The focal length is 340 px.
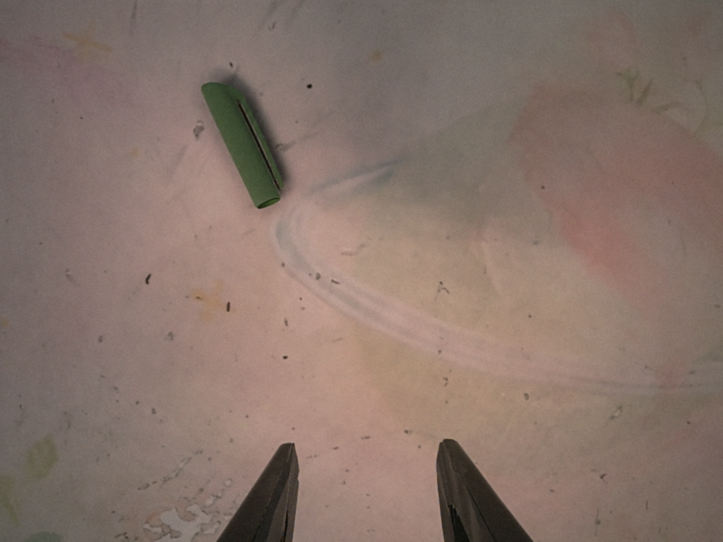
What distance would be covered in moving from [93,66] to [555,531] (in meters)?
0.335

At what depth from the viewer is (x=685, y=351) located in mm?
172

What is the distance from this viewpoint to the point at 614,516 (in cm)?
18.4

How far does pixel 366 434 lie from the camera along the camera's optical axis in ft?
0.600

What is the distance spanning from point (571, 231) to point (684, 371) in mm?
94

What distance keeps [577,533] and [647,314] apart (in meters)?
0.124

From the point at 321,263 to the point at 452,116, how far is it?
9.5 cm

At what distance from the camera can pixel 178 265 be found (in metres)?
0.175

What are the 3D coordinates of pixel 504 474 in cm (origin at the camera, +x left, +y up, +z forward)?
(-7.6, -10.9, 18.3)

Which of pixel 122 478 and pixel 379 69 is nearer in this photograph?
pixel 379 69

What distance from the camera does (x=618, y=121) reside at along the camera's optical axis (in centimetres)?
16.0

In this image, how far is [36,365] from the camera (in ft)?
0.604

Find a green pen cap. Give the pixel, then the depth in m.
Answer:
(244, 141), 0.154 m

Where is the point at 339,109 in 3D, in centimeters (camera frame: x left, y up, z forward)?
(1.1, 7.7, 16.3)

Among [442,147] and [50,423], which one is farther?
[50,423]

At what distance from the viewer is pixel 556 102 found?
0.160 meters

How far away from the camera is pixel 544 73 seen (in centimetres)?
15.9
